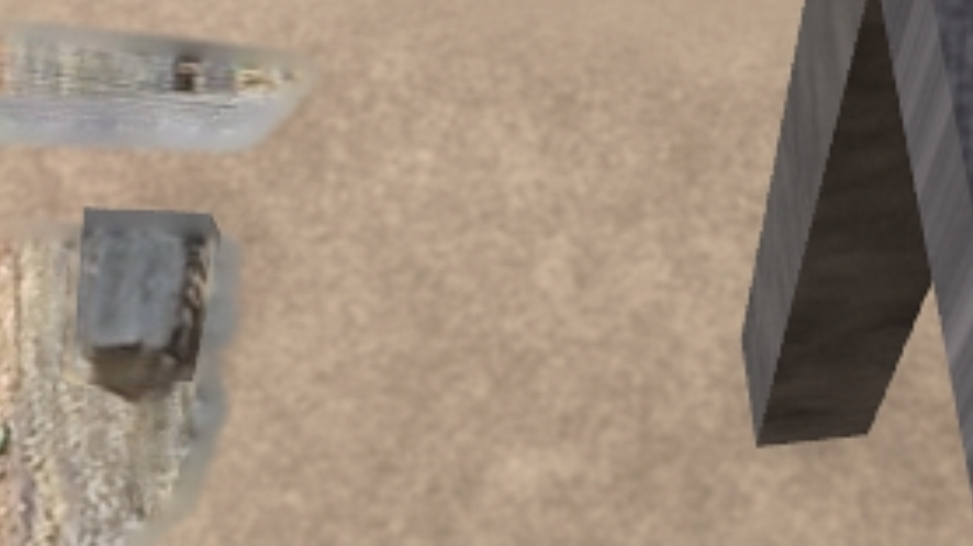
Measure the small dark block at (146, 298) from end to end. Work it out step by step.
Physical span ≈ 10.8 cm
Endpoints: (141, 384), (152, 210)
Span in pixels = √((152 - 141)² + (384 - 210)²) = 174 px
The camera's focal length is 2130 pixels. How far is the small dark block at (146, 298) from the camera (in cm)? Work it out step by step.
Depth = focal length × physical span / span in pixels = 2130 × 10.8 / 174 = 132.2 cm
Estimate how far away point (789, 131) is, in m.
1.012
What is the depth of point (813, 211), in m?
0.954
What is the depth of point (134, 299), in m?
1.309
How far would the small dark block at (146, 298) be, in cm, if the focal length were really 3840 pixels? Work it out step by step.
Depth = focal length × physical span / span in pixels = 3840 × 10.8 / 174 = 238.3 cm
